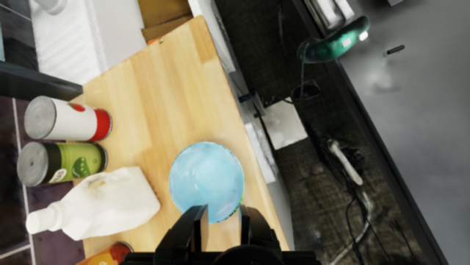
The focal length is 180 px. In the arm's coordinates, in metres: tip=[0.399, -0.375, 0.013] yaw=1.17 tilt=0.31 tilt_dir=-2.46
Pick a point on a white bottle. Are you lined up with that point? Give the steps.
White bottle: pixel (102, 213)
Where the gripper would land: (232, 210)
Gap right in the image: about -0.100 m
Gap up in the image: about 0.000 m
Image right, in the arm's axes = (cos(yaw), sin(yaw)) = (cos(1.17), sin(1.17)) = (0.390, 0.921)
Image up, in the arm's axes = (-sin(yaw), cos(yaw)) = (-0.921, 0.390)
Move = gap right * image right + gap up * image up = -0.100 * (0.390, 0.921) + 0.000 * (-0.921, 0.390) = (-0.039, -0.092) m
Goal = tip + move = (0.399, -0.375) + (-0.039, -0.092) = (0.360, -0.467) m
Length of the move = sqrt((-0.039)^2 + (-0.092)^2) = 0.100 m
Lined up (within 0.02 m)? 0.100 >= 0.02, so no
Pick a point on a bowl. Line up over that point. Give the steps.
Bowl: pixel (215, 163)
Where the gripper would land: (232, 210)
Gap right in the image: about -0.025 m
Gap up in the image: about 0.037 m
Image right, in the arm's axes = (cos(yaw), sin(yaw)) = (cos(1.17), sin(1.17)) = (0.390, 0.921)
Image up, in the arm's axes = (-sin(yaw), cos(yaw)) = (-0.921, 0.390)
Move = gap right * image right + gap up * image up = -0.025 * (0.390, 0.921) + 0.037 * (-0.921, 0.390) = (-0.044, -0.009) m
Goal = tip + move = (0.399, -0.375) + (-0.044, -0.009) = (0.355, -0.384) m
Length of the move = sqrt((-0.044)^2 + (-0.009)^2) = 0.045 m
Lined up before moving (within 0.02 m)? 0.045 >= 0.02, so no
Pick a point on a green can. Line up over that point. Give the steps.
Green can: pixel (67, 157)
Where the gripper would land: (232, 210)
Gap right in the image: about -0.172 m
Gap up in the image: about 0.043 m
Image right, in the arm's axes = (cos(yaw), sin(yaw)) = (cos(1.17), sin(1.17)) = (0.390, 0.921)
Image up, in the arm's axes = (-sin(yaw), cos(yaw)) = (-0.921, 0.390)
Move = gap right * image right + gap up * image up = -0.172 * (0.390, 0.921) + 0.043 * (-0.921, 0.390) = (-0.107, -0.142) m
Goal = tip + move = (0.399, -0.375) + (-0.107, -0.142) = (0.292, -0.517) m
Length of the move = sqrt((-0.107)^2 + (-0.142)^2) = 0.178 m
Lined up before moving (within 0.02 m)? 0.178 >= 0.02, so no
